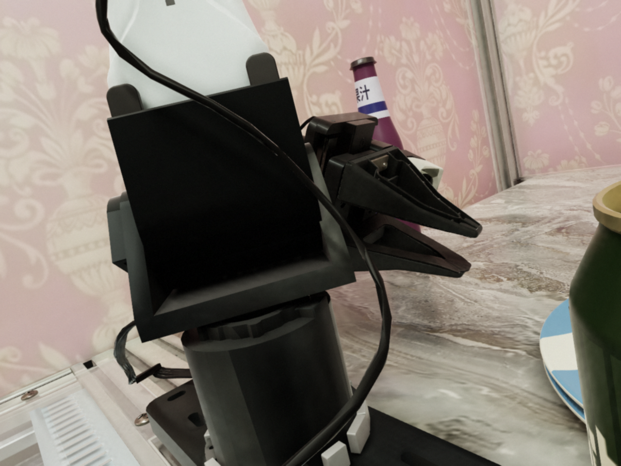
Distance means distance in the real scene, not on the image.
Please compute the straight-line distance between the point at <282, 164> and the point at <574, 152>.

80.2 centimetres

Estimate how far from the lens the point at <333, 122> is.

23.9 centimetres

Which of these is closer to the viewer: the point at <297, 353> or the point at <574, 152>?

The point at <297, 353>

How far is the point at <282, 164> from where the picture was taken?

15.9 centimetres

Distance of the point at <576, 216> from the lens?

48.3 centimetres

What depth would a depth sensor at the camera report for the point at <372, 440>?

17.4 centimetres

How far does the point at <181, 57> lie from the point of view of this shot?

15.8 centimetres

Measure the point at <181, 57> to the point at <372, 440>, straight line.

16.5 centimetres

